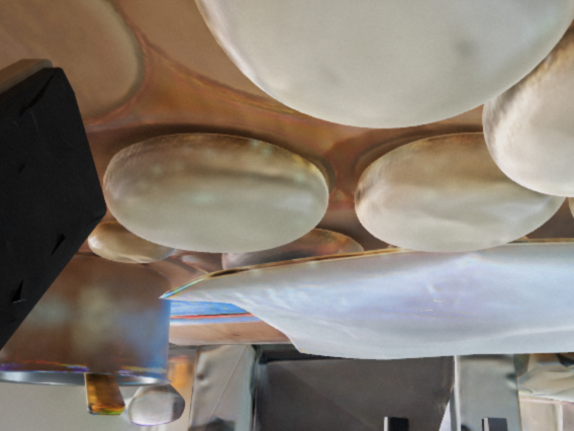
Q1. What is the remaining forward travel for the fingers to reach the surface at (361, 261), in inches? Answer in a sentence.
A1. Projected onto the approach axis, the distance from the fingertips to the surface at (361, 261) comes to 6.9 in.

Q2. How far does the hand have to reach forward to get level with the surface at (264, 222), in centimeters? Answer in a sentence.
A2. Along the gripper's pointing direction, the surface at (264, 222) lies ahead of the fingertips by 13.1 cm.

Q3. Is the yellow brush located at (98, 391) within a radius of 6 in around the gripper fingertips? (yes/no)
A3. no

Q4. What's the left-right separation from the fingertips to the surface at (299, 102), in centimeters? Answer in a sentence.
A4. I need to move sideways to line up with the surface at (299, 102), and the move is 2.1 cm to the left.

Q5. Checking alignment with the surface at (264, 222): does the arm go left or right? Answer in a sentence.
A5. To center on the surface at (264, 222), the arm must translate left.

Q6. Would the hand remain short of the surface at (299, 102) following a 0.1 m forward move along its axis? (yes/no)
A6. no

